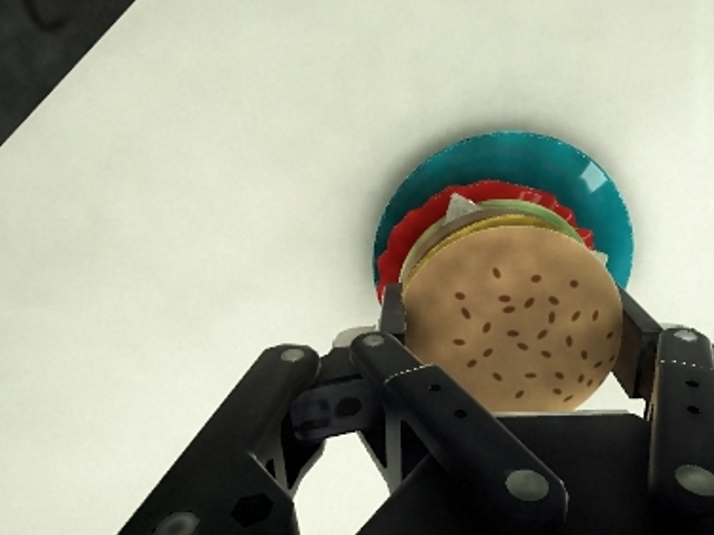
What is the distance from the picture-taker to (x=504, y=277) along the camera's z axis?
12.6 cm

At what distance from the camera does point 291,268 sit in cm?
20.5

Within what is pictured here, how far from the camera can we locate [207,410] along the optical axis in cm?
23.3

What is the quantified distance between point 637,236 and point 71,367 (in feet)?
0.786

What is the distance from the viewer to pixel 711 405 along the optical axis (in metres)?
0.080

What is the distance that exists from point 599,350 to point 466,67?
10.5 cm

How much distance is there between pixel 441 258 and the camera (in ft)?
0.450

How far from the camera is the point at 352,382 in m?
0.116

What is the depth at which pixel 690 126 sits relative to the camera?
0.168 m

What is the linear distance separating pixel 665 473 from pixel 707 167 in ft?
0.501

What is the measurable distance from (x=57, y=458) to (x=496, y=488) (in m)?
0.244

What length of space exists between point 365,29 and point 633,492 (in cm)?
15.6

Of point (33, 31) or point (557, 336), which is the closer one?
point (557, 336)

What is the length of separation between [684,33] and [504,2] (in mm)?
63

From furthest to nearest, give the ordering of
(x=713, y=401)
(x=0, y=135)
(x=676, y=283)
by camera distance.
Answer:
(x=0, y=135), (x=676, y=283), (x=713, y=401)

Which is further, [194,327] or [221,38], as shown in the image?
[194,327]

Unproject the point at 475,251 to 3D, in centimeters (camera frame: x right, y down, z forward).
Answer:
(3.3, -0.4, 13.1)

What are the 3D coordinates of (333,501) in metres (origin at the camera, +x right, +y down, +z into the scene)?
(-0.009, 0.116, 0.246)

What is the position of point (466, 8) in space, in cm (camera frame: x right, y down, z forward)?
(3.8, -8.5, 16.5)

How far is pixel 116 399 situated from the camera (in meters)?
0.235

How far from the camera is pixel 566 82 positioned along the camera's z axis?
168 millimetres

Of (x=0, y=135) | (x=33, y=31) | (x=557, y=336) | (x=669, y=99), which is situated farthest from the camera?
(x=0, y=135)
